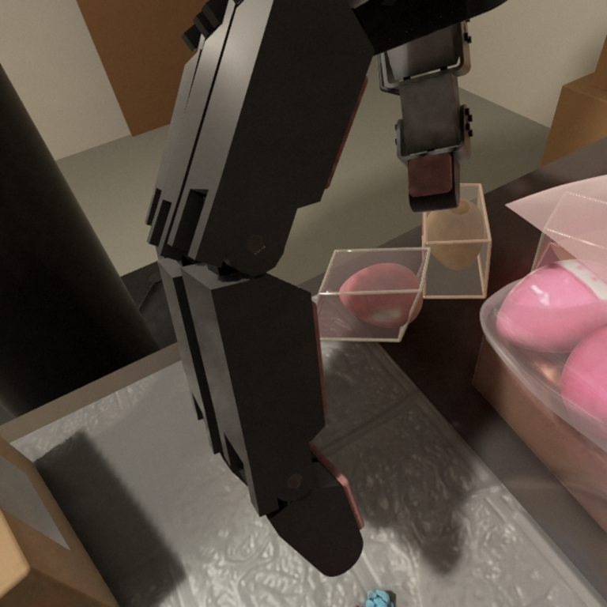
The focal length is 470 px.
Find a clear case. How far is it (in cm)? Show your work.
Position in the image: (367, 288)
Opposite edges: (318, 293), (422, 295)
Size in the image = sqrt((422 - 318)^2 + (295 - 293)^2) = 104 px
Real size ≈ 6.2 cm
Distance = focal length * real size / size in the image = 470 * 6.2 / 104 = 28.0 cm
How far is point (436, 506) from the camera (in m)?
0.24
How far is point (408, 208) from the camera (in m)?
1.61
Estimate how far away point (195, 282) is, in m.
0.10
